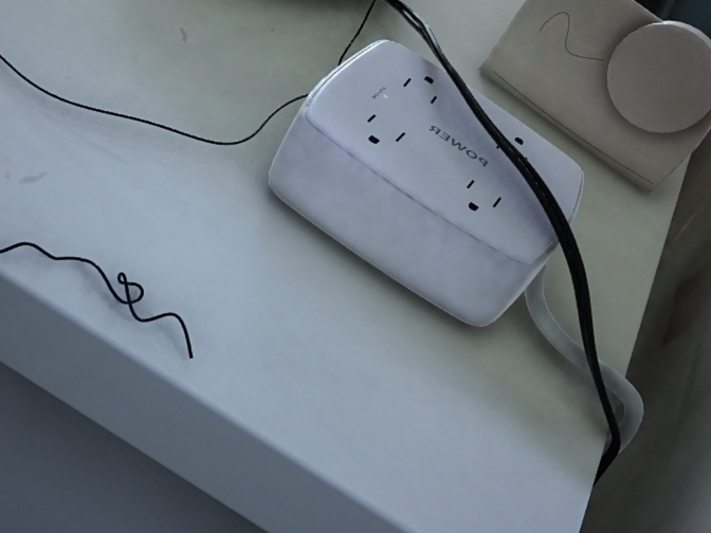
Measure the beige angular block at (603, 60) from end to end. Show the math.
Real size ≈ 10.8 cm
Edge pixels: (523, 2), (705, 134)
Apparent size = √((705 − 523)² + (134 − 2)²) = 225 px
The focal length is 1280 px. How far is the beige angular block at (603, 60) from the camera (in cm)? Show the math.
Depth = focal length × real size ÷ apparent size = 1280 × 10.8 ÷ 225 = 61.4 cm
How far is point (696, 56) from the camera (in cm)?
59.0
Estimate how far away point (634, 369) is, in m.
0.749
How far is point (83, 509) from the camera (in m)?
0.466
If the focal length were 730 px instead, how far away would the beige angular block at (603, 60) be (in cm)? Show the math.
Depth = focal length × real size ÷ apparent size = 730 × 10.8 ÷ 225 = 35.0 cm
